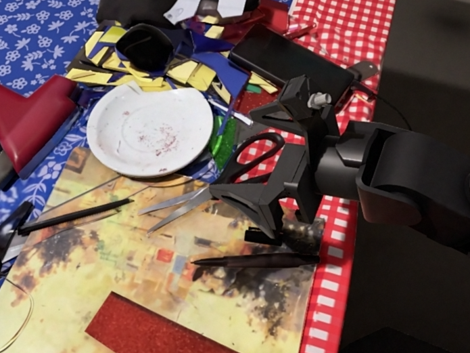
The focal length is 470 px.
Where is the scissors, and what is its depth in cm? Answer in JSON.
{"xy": [239, 170], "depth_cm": 57.0}
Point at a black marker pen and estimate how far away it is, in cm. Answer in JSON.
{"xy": [249, 261], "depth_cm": 50.7}
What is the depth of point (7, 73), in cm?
64.1
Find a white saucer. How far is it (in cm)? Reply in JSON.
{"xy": [166, 122], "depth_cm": 60.4}
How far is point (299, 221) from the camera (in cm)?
45.5
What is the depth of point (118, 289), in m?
0.50
